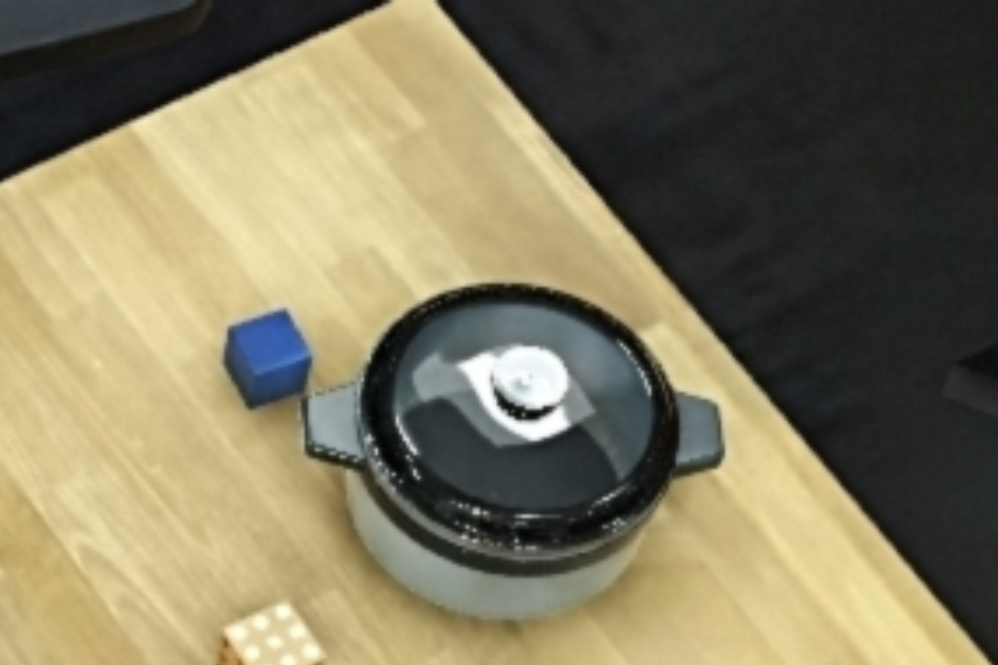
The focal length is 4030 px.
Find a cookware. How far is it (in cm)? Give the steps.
Position in the image: (541, 404)
Edge pixels: (360, 416), (679, 416)
Size in the image = 679 − 360 = 319 px
True size ≈ 12.1 cm
Distance from the camera = focal length × true size / size in the image = 4030 × 12.1 / 319 = 152.9 cm
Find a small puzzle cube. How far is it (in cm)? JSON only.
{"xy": [250, 659], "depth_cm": 151.1}
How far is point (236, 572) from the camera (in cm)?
156.5
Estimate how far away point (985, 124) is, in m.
2.64
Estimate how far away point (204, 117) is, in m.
1.68
